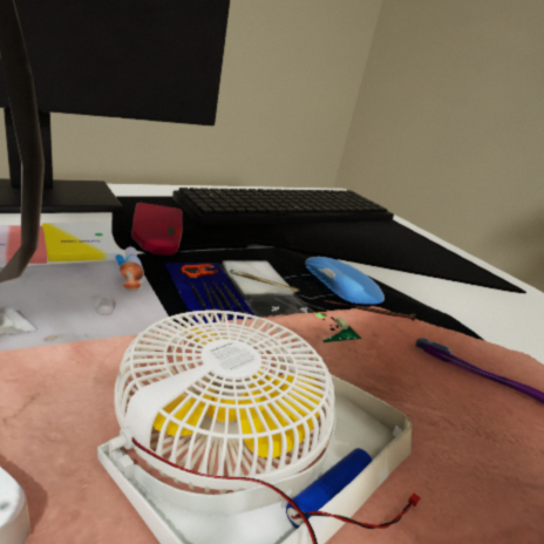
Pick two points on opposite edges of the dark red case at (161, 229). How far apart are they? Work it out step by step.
Physical span ≈ 6.7 cm
Opposite edges: (132, 225), (181, 233)
Span in pixels = √((181 - 132)² + (233 - 225)²) = 50 px
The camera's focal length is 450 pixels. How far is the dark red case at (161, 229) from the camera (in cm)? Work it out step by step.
Distance from the camera = focal length × physical span / span in pixels = 450 × 6.7 / 50 = 60.3 cm
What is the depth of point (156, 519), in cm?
25.3
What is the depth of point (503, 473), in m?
0.350
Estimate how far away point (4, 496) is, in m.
0.239
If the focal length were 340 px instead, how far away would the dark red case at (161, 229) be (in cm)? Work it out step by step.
Distance from the camera = focal length × physical span / span in pixels = 340 × 6.7 / 50 = 45.6 cm
